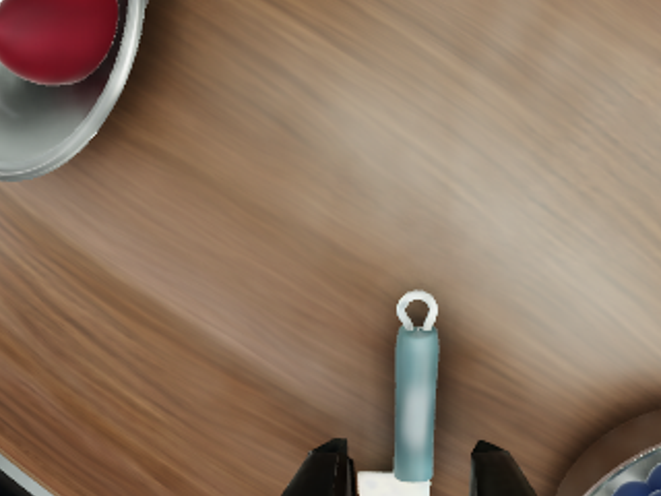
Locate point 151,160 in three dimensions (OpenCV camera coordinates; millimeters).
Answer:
(-60, -29, 180)

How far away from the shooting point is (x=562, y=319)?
0.168 metres

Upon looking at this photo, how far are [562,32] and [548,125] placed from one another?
1.15 inches

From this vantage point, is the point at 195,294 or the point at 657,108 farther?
the point at 195,294

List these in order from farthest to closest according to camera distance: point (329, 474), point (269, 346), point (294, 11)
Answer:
point (269, 346) > point (294, 11) > point (329, 474)

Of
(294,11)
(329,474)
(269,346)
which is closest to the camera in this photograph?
(329,474)

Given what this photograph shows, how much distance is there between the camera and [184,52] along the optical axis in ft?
0.556

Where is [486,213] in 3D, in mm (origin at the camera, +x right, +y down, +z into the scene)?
(47, -10, 165)

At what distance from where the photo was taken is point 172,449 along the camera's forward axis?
0.207 metres

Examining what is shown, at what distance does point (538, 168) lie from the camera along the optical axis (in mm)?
159

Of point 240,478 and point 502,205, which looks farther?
point 240,478

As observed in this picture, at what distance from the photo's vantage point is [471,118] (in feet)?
0.521

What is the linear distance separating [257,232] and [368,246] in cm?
3.6

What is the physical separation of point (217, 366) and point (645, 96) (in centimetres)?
16.9

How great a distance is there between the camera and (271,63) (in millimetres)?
165

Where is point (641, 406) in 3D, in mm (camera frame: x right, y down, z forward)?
(109, 57, 170)

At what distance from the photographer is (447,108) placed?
0.159m

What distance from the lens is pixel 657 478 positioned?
16.4 cm

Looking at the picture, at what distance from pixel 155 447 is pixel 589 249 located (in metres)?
0.179

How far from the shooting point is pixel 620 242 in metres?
0.159

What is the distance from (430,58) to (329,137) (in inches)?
1.52

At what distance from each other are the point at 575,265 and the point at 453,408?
0.209 feet

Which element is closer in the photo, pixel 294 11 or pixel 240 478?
pixel 294 11
